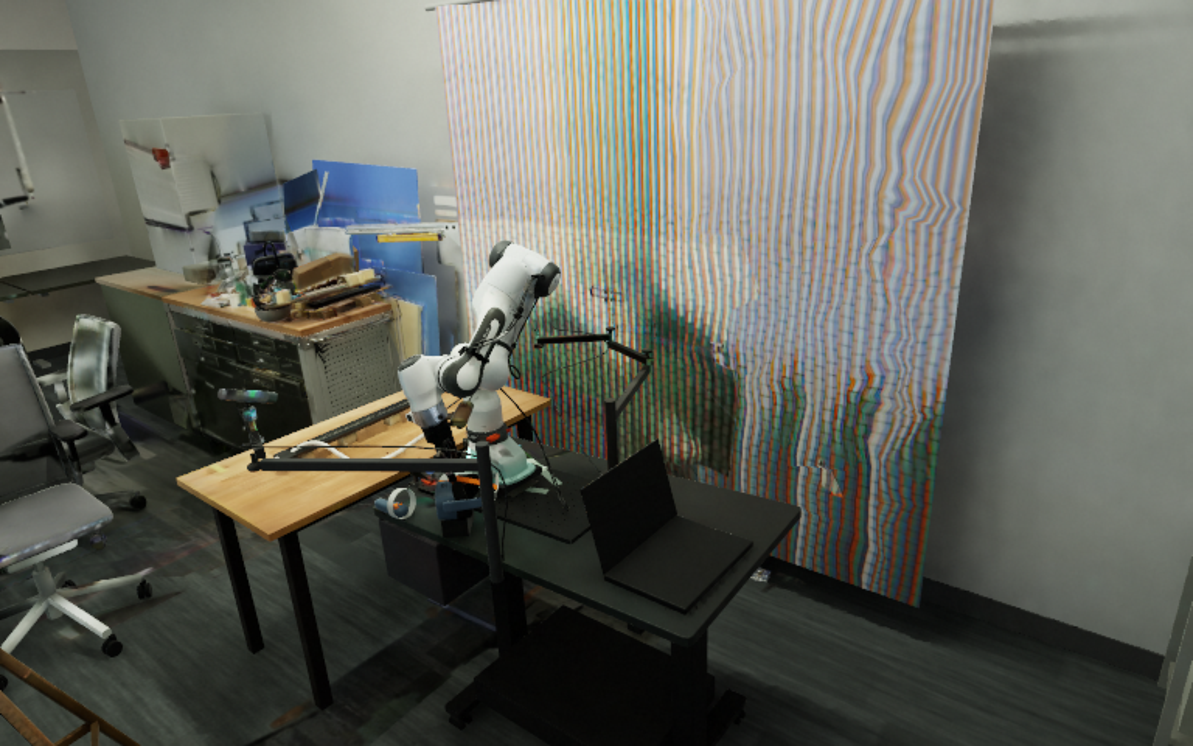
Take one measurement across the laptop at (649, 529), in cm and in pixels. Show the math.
Actual size ≈ 38.2 cm
Edges: (599, 475), (707, 592)
Apparent size = √((707 - 599)² + (592 - 475)²) = 159 px
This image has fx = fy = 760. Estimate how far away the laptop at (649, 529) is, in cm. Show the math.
Distance from the camera = focal length · actual size / apparent size = 760 · 38.2 / 159 = 182.6 cm
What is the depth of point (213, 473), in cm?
254.8
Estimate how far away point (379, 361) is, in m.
3.718
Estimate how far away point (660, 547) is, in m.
1.981
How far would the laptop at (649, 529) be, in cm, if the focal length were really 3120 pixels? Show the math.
Distance from the camera = focal length · actual size / apparent size = 3120 · 38.2 / 159 = 749.6 cm
